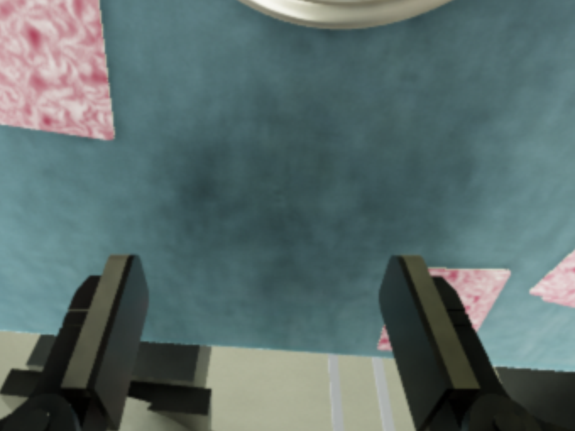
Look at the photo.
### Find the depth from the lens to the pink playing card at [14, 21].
131 millimetres

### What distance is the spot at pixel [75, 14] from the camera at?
131 millimetres

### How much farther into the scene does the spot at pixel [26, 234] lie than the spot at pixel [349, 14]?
76 millimetres

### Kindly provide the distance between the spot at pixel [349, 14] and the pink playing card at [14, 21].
116 millimetres

